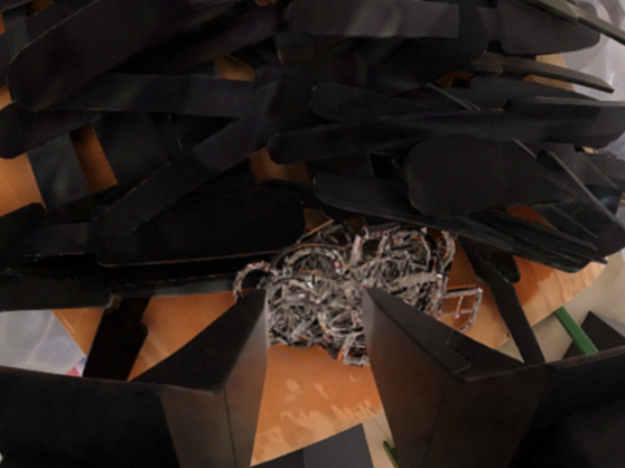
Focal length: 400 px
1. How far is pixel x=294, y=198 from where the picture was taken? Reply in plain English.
From the lens, pixel x=294, y=198 is about 110 mm away.
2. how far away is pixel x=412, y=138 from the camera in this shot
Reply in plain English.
Pixel x=412, y=138 appears at a camera distance of 96 mm.
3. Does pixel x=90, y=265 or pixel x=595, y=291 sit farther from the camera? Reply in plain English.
Of pixel x=90, y=265 and pixel x=595, y=291, the more distant from the viewpoint is pixel x=595, y=291.
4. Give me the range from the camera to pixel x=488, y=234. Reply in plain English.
The z-distance from the camera to pixel x=488, y=234 is 111 mm.
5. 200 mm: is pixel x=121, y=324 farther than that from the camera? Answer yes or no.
no
